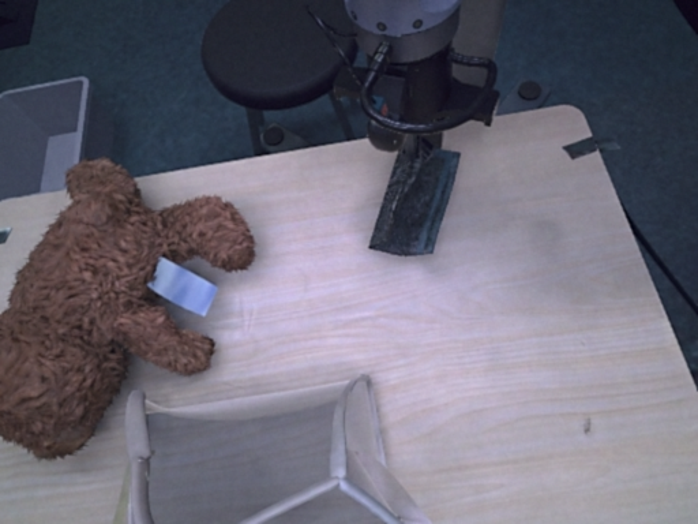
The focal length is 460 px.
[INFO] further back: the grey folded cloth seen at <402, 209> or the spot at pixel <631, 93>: spot at pixel <631, 93>
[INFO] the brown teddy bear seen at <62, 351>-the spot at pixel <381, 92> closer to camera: spot at pixel <381, 92>
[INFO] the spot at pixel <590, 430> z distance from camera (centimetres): 43.9
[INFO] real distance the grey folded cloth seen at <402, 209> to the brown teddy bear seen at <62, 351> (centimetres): 37.9
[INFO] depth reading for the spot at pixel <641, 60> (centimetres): 135.0
